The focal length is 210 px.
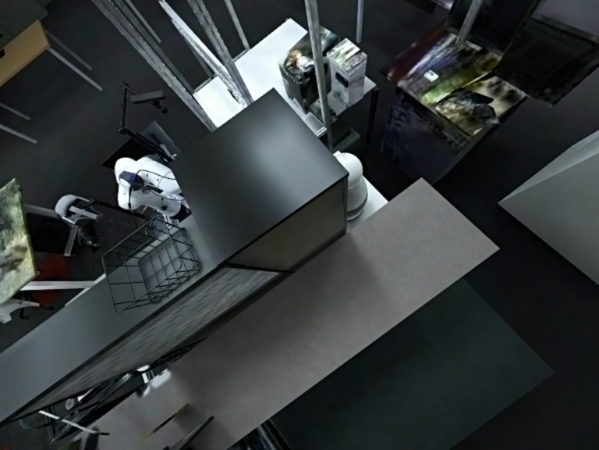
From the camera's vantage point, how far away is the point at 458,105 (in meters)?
1.330

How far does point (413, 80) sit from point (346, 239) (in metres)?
1.389

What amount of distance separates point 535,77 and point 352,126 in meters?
1.485

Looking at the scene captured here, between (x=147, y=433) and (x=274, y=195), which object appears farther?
(x=147, y=433)

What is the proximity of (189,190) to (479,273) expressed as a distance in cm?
230.5

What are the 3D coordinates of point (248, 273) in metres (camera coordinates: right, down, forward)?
(-0.135, 0.127, 0.552)

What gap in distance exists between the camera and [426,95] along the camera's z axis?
139.3cm

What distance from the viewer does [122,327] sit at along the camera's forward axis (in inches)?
16.09

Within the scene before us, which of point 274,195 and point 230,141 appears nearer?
point 274,195

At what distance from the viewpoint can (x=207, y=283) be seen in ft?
1.460

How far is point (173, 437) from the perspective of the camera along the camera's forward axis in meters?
0.735

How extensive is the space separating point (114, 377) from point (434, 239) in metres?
1.130

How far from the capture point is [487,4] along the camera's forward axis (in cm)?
120.3

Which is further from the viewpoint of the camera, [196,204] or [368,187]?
[368,187]

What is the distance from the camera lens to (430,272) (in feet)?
2.278

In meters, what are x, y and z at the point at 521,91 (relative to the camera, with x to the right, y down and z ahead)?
(1.343, -0.805, 1.261)

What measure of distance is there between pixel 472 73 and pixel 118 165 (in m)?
2.180

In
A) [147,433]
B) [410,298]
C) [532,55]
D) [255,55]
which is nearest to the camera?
[410,298]

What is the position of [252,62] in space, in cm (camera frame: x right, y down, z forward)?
(-44.6, -153.8, 197.0)

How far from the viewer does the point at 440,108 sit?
1.351 m

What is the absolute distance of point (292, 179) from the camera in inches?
16.04

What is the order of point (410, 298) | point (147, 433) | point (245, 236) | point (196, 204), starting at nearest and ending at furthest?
point (245, 236), point (196, 204), point (410, 298), point (147, 433)

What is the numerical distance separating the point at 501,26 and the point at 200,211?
1949 millimetres
